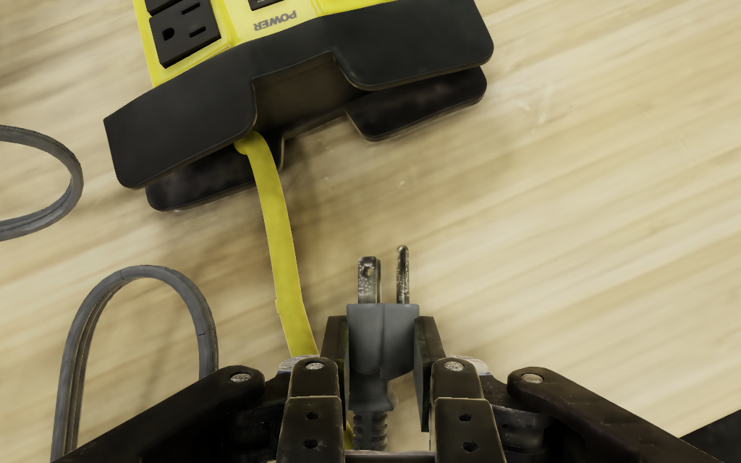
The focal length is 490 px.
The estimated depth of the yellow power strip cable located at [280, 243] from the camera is 19.2 cm.
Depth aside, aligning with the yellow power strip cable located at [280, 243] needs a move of 3.9 cm to the left and 2.9 cm up.
